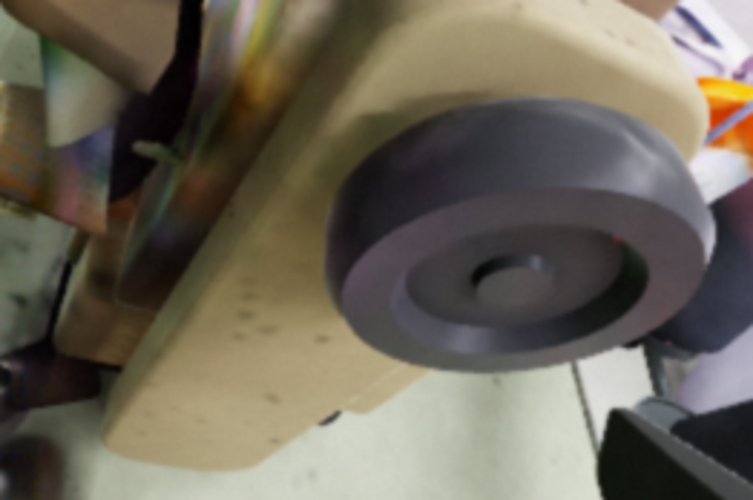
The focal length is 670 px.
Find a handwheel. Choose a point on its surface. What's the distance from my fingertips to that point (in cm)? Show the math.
Where the fingertips would meet: pixel (286, 434), depth ≈ 10.5 cm
Handwheel: pixel (467, 245), depth ≈ 15.4 cm
Forward = object depth - fingertip depth = 15.4 - 10.5 = 4.9 cm
Right of the fingertips ≈ 3.9 cm
Down from the fingertips ≈ -2.3 cm
Total distance = sqrt(forward^2 + right^2 + down^2) = sqrt(4.9^2 + 3.9^2 + (-2.3)^2) = 6.7 cm
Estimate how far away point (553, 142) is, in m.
0.13
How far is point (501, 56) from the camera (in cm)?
15.5
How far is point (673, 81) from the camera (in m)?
0.16
